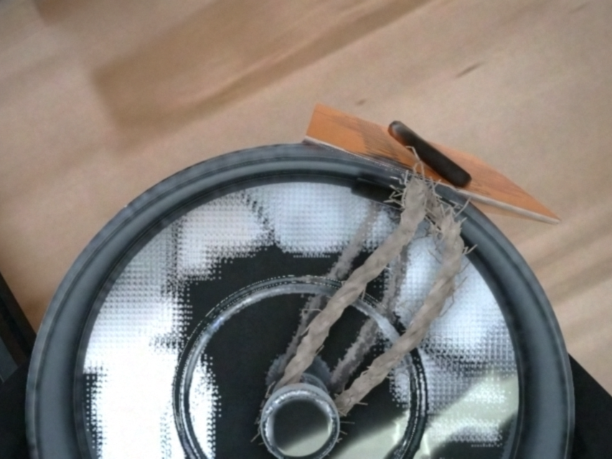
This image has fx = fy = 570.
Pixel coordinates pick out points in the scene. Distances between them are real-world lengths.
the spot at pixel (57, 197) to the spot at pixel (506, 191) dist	6.4 inches
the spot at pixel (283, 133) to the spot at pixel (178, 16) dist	2.1 inches
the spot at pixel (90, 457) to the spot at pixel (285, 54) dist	5.7 inches
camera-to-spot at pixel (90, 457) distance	3.4 inches
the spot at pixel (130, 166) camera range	7.7 inches
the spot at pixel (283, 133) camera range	7.7 inches
